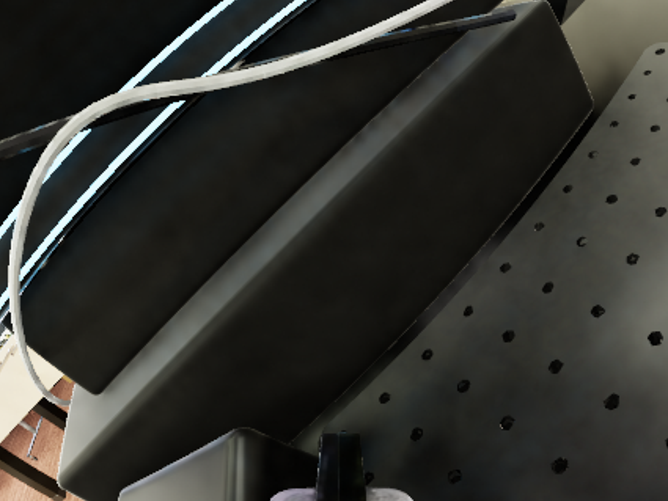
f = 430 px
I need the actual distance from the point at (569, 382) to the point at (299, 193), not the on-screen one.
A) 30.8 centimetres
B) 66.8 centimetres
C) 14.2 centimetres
C

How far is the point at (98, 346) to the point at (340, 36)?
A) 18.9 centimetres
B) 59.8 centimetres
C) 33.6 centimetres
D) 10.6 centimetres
A

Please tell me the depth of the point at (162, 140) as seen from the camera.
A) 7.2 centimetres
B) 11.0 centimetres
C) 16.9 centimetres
C

